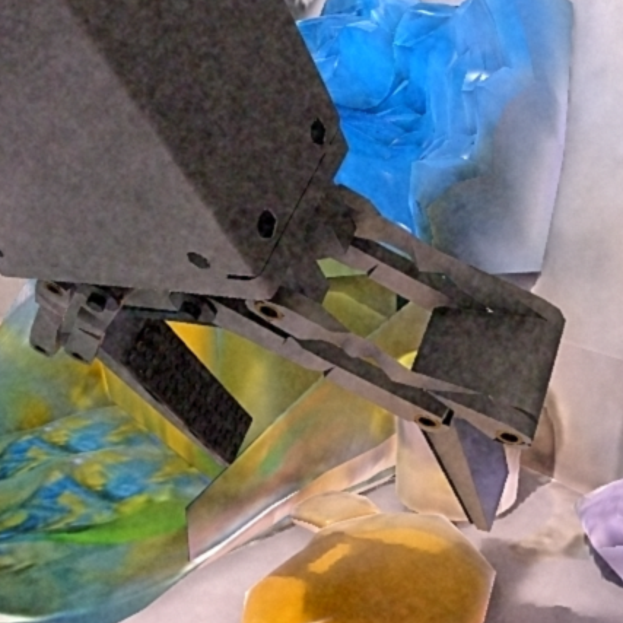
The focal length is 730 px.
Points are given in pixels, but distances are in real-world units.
Q: distance between the point at (289, 329) and the point at (232, 28)? Answer: 2.3 inches
Report the depth value at the point at (244, 177). Answer: 4.5 inches
quick q: the point at (406, 593) under 20 inches from the cam? Answer: yes
